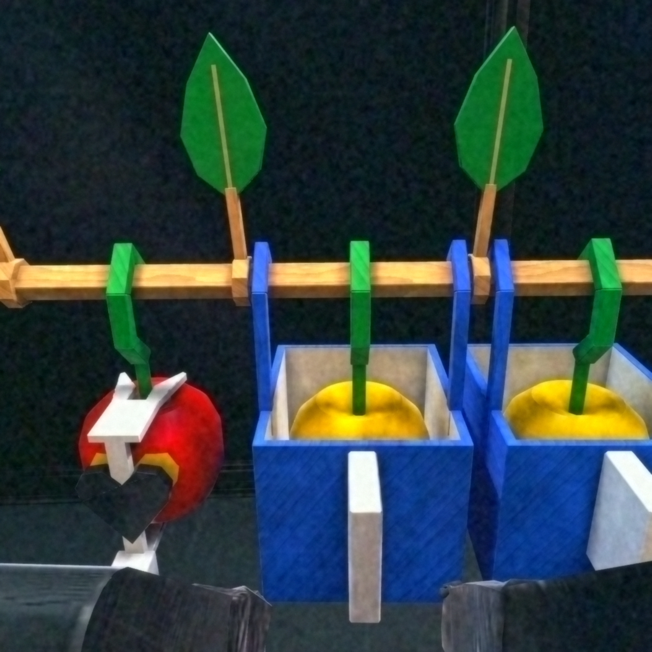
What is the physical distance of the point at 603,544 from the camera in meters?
0.16

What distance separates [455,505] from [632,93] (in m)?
0.33

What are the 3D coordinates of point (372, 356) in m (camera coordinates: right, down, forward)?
(0.018, 0.012, 0.224)

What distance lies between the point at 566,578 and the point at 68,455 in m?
0.45

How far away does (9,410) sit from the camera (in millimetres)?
431

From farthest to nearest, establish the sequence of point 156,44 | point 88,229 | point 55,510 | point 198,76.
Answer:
point 55,510, point 88,229, point 156,44, point 198,76

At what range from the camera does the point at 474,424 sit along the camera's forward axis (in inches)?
7.74

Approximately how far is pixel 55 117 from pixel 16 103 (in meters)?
0.03

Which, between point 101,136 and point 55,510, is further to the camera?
point 55,510

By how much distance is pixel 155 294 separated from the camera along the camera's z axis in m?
0.17

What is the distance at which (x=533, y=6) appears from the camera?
351 millimetres

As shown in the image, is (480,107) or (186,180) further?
(186,180)

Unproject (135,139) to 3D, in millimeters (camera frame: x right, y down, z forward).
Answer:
(-122, -119, 369)

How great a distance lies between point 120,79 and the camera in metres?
0.36

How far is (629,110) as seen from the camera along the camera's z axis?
0.37 m

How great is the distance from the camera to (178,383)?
0.631ft

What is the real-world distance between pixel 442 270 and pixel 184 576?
28.4 cm

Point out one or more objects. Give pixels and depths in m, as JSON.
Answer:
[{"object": "yellow apple", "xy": [357, 403], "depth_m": 0.186}, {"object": "tree", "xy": [222, 124], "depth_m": 0.159}, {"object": "blue box", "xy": [397, 491], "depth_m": 0.164}]
